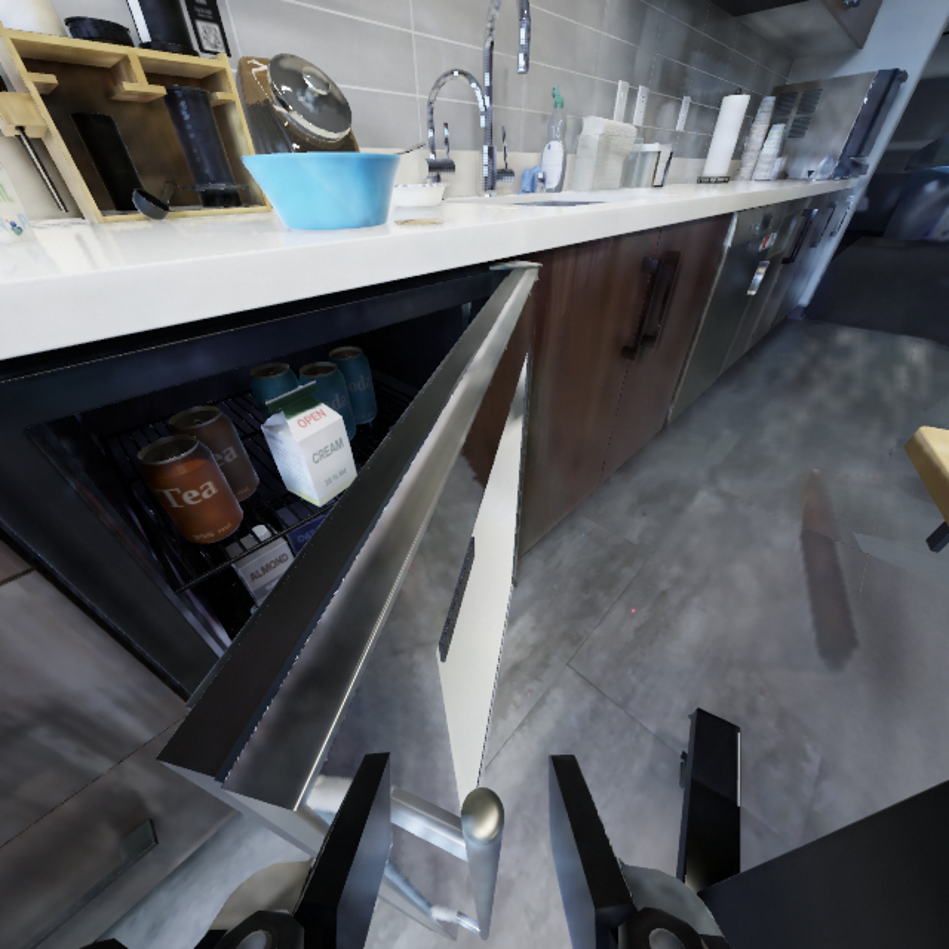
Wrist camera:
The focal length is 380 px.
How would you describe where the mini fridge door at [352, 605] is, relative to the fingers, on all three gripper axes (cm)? 3.5 left / 4.1 up / 1.7 forward
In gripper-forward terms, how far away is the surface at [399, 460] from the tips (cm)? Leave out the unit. 7.4
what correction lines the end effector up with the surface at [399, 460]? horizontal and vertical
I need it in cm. 3.3 left / 9.3 up
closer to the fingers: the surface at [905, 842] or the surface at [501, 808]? surface at [501, 808]
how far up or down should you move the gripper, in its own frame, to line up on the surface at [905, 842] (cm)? 14.2 down
